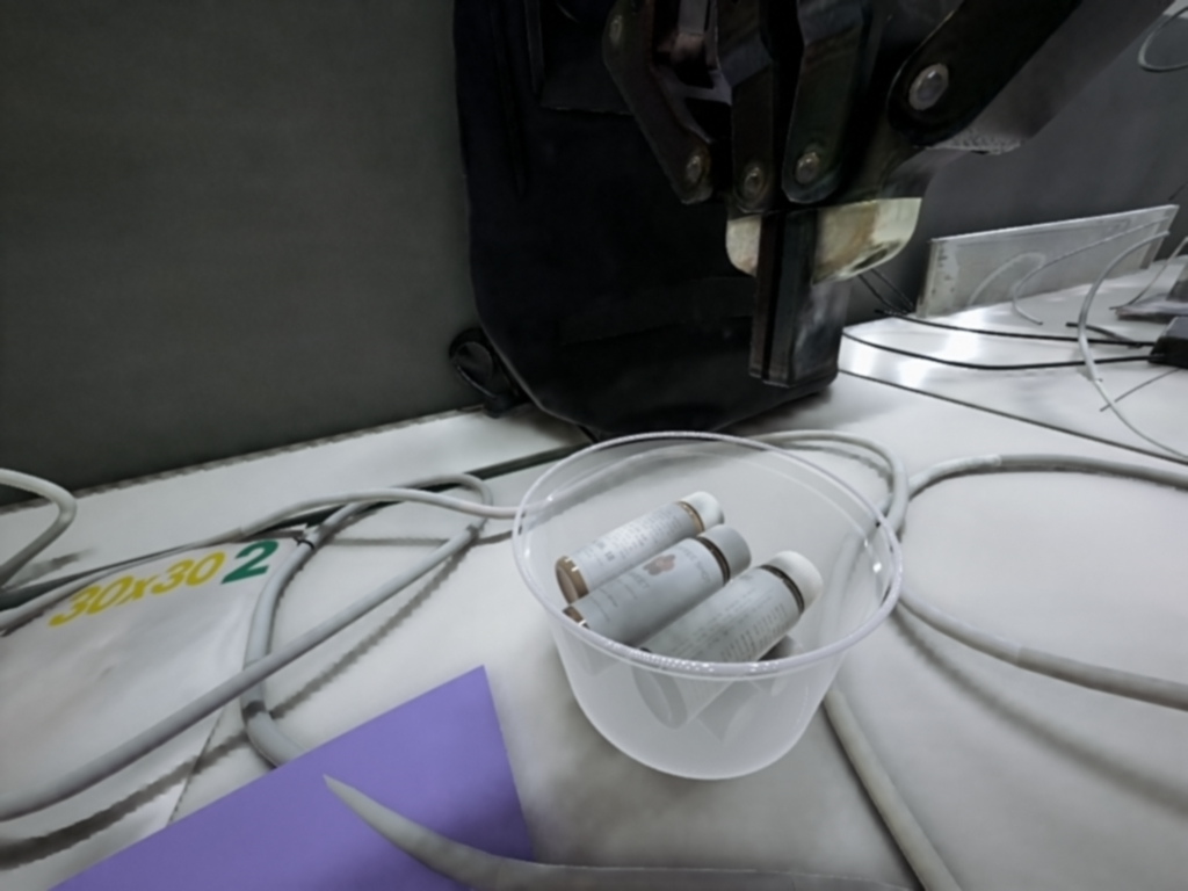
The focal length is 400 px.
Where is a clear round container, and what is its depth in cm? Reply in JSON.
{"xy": [751, 712], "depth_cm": 10.4}
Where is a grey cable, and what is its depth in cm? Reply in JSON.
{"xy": [113, 761], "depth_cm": 12.8}
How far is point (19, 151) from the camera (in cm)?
26.6
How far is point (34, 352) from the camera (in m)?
0.307
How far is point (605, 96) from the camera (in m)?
0.264
